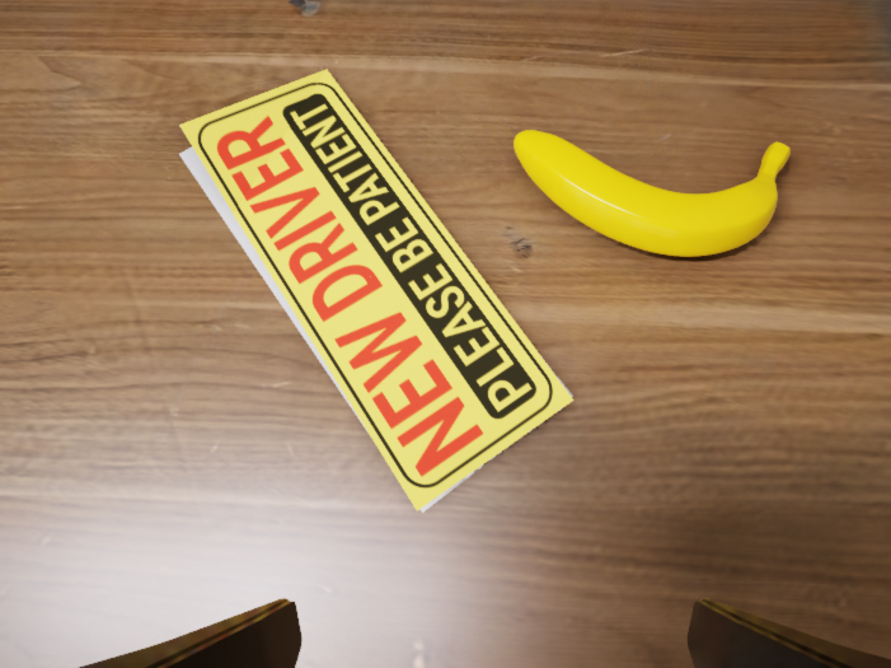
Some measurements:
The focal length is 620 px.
Question: Is 50 cm more than the distance from the fingertips to the bumper sticker located at (322, 186)?
Answer: Yes.

Question: Is 50 cm more than the distance from the fingertips to the yellow banana?
Answer: Yes.

Question: Is 20 cm more than the distance from the fingertips to point (845, 470)?
Answer: No.

Question: Is 50 cm more than the distance from the fingertips to point (830, 402)?
Answer: Yes.

Question: Is 50 cm more than the distance from the fingertips to point (104, 202)?
Answer: Yes.

